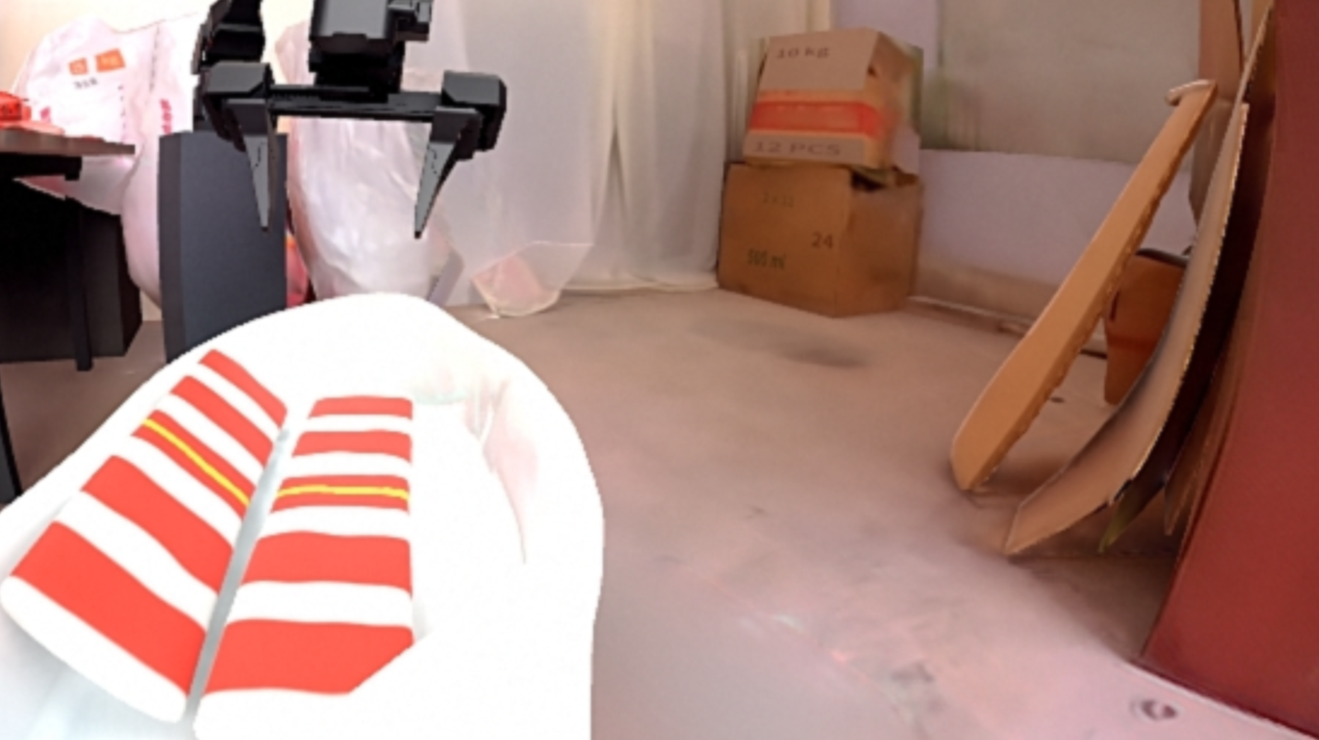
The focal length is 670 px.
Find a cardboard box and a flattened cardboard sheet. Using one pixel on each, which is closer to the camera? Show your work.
Cardboard box: at (772, 215), depth ≈ 206.1 cm
Flattened cardboard sheet: at (1117, 464), depth ≈ 53.9 cm
Comparison: 53.9 < 206.1
Closer: flattened cardboard sheet
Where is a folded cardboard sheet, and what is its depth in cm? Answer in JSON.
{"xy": [1071, 307], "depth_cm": 69.7}
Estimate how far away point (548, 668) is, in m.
0.19
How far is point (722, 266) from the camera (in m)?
2.27
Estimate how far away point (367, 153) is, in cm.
127.3
